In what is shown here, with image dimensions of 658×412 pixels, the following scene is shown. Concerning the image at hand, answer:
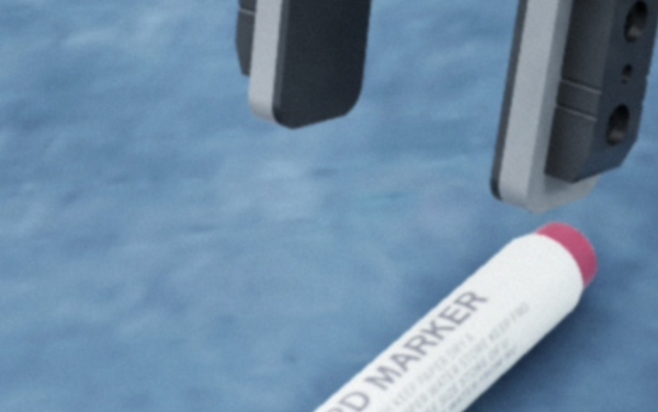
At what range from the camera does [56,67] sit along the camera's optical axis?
0.471 m

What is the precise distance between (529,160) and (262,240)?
4.31 inches

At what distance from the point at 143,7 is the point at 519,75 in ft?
0.653

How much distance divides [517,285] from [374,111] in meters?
0.091

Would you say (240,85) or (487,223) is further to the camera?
(240,85)

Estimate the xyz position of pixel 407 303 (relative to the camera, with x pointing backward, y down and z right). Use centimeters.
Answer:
(-38.9, 1.8, 1.4)

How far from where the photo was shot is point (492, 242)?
15.90 inches

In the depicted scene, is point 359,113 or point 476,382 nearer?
point 476,382

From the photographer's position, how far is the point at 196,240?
0.411 metres

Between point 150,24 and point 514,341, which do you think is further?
point 150,24

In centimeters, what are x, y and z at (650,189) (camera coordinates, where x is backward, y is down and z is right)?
(-41.5, -0.3, 6.3)

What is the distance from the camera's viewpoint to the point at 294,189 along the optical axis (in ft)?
1.390

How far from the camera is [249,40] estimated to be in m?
0.344

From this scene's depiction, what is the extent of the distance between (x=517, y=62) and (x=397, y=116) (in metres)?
0.137

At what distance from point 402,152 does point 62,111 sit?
7.7 centimetres

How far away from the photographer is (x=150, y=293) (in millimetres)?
398

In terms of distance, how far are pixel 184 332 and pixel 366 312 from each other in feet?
0.110

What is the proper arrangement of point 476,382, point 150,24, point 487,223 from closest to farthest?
point 476,382 → point 487,223 → point 150,24

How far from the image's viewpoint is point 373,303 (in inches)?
15.36

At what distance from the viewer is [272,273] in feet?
1.314

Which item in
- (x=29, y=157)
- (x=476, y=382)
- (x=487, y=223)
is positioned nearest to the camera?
(x=476, y=382)

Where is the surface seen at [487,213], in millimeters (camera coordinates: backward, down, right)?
(-412, 1, 31)

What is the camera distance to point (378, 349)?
37.9 centimetres
